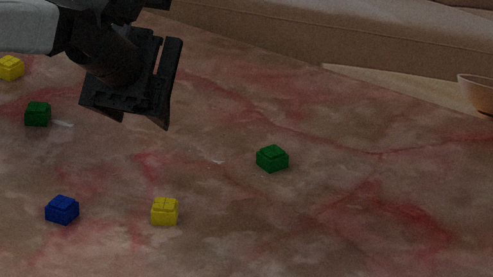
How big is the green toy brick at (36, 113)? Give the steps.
Actual size ≈ 4.0 cm
Opposite edges: (24, 113), (51, 115)
Size in pixels = √((51 - 24)² + (115 - 113)²) = 27 px
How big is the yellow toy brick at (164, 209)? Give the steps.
Actual size ≈ 3.7 cm
Opposite edges: (163, 225), (165, 197)
Size in pixels = √((165 - 163)² + (225 - 197)²) = 28 px
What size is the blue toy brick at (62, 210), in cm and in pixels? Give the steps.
Actual size ≈ 4.4 cm
Opposite edges: (47, 205), (78, 215)
Size in pixels = √((78 - 47)² + (215 - 205)²) = 33 px
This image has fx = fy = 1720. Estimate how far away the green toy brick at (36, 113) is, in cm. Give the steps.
Depth = focal length × actual size / size in pixels = 1720 × 4.0 / 27 = 254.8 cm
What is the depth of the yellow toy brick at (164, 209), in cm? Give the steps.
Depth = focal length × actual size / size in pixels = 1720 × 3.7 / 28 = 227.3 cm
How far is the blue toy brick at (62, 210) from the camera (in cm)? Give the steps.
Depth = focal length × actual size / size in pixels = 1720 × 4.4 / 33 = 229.3 cm
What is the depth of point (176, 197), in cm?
224.4
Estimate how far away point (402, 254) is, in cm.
213.9
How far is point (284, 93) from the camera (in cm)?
249.5
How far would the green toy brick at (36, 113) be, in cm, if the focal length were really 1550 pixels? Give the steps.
Depth = focal length × actual size / size in pixels = 1550 × 4.0 / 27 = 229.6 cm
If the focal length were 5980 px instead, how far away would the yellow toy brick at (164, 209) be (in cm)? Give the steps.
Depth = focal length × actual size / size in pixels = 5980 × 3.7 / 28 = 790.2 cm
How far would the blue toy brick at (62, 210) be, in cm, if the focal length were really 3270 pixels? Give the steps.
Depth = focal length × actual size / size in pixels = 3270 × 4.4 / 33 = 436.0 cm
